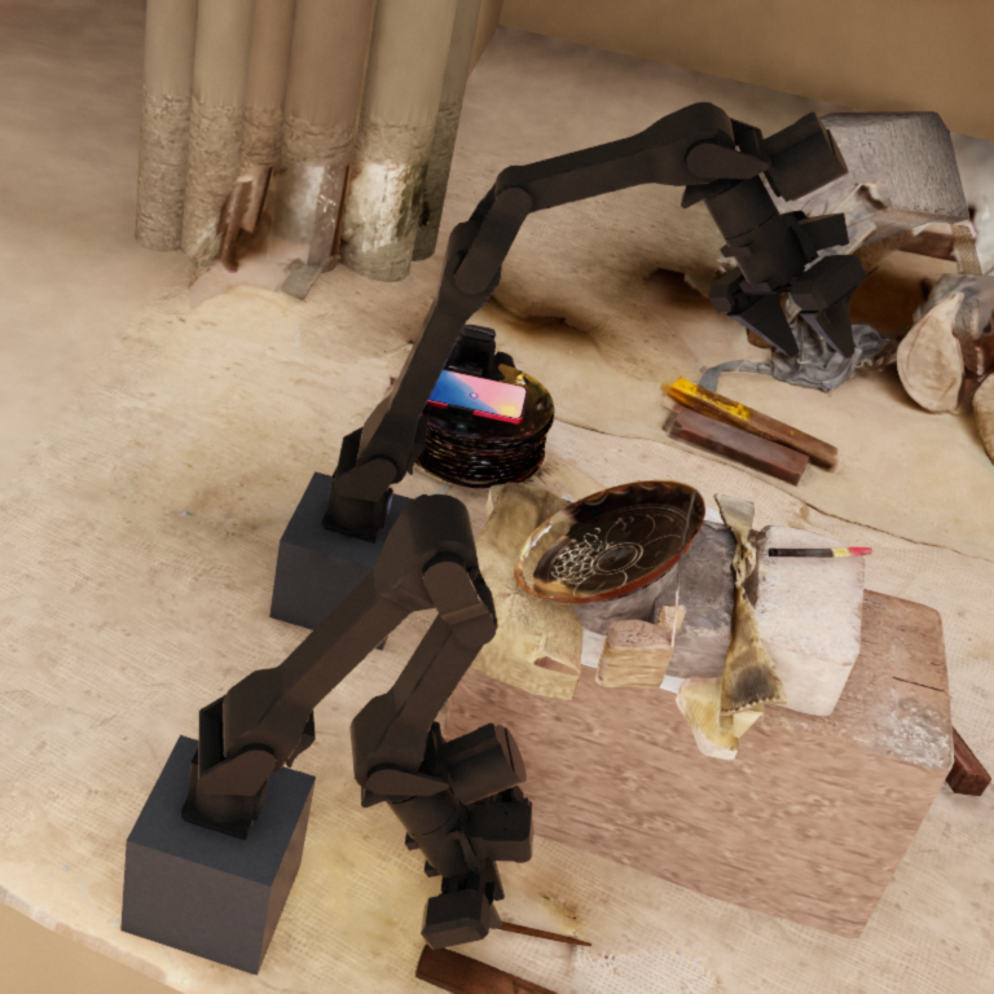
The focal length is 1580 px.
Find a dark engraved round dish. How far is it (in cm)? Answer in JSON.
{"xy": [623, 520], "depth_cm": 164.4}
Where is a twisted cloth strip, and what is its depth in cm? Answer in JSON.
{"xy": [750, 677], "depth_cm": 146.0}
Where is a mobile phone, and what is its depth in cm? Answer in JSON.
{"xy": [483, 394], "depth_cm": 210.9}
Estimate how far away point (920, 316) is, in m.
2.509
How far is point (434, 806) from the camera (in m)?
1.473
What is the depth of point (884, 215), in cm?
244.5
